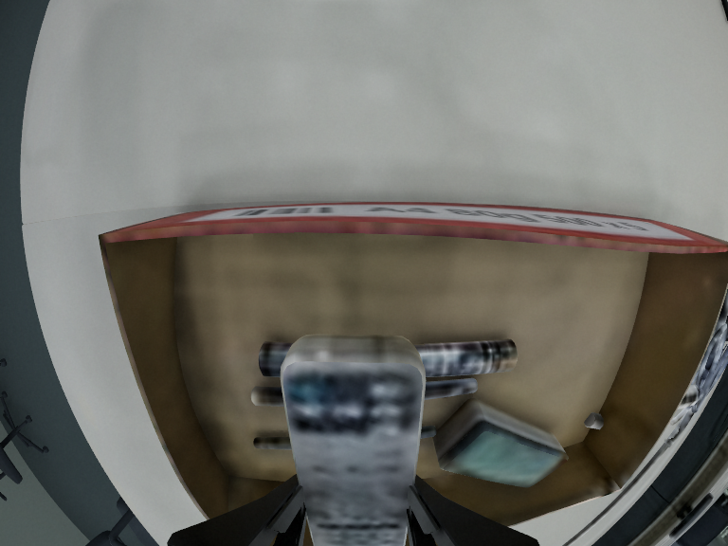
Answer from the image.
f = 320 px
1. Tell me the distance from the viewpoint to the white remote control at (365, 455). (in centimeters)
It's roughly 10.1cm from the lens.
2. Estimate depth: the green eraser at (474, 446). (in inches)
I'd estimate 6.6in.
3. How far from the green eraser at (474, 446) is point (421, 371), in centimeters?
It comes to 11.9cm.
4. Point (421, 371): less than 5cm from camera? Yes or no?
no
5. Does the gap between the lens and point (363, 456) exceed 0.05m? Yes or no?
yes
